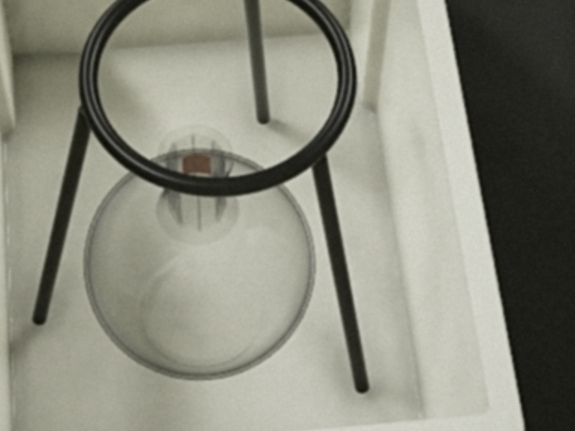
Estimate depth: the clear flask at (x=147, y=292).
Around 53.8 centimetres.
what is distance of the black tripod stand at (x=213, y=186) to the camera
Around 48.5 centimetres.
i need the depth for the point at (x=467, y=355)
Around 49.1 centimetres.
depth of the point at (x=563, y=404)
Around 59.2 centimetres.
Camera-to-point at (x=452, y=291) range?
Around 50.8 centimetres.
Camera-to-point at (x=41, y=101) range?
Around 64.6 centimetres.
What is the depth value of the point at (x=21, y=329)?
Around 59.8 centimetres.
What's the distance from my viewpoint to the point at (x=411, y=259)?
Around 58.8 centimetres.
